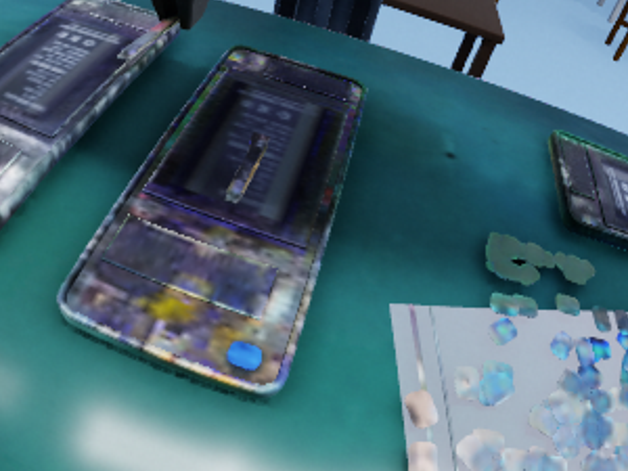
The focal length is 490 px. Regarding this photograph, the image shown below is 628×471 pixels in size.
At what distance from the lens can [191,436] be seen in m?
0.13

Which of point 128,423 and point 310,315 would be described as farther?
point 310,315

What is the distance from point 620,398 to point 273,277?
0.451 ft

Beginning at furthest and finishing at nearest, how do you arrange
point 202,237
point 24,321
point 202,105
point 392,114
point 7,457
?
point 392,114 → point 202,105 → point 202,237 → point 24,321 → point 7,457

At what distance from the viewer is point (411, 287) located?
0.570 feet

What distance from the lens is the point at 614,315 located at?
17.9 cm

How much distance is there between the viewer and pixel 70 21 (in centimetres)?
21.3

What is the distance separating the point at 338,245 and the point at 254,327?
49 millimetres

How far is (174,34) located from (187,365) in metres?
0.17

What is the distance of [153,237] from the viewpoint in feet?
0.51

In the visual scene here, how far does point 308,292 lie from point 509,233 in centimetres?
9.8

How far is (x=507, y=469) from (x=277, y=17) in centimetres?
25.7

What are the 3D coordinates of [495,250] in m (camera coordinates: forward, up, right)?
(0.188, -0.008, 0.072)

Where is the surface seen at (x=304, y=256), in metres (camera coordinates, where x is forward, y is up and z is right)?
(0.164, -0.007, -0.003)

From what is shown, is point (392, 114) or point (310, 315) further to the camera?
point (392, 114)

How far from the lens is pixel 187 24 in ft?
0.52

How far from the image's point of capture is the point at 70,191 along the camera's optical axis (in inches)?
6.51

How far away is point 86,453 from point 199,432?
3.2 cm

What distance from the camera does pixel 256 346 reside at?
14.2 cm

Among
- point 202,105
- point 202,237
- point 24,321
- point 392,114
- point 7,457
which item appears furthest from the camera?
point 392,114

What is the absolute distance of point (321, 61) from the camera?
9.79 inches

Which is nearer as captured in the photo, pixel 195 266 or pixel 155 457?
pixel 155 457

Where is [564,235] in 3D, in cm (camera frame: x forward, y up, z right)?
(20.6, -0.4, 11.5)
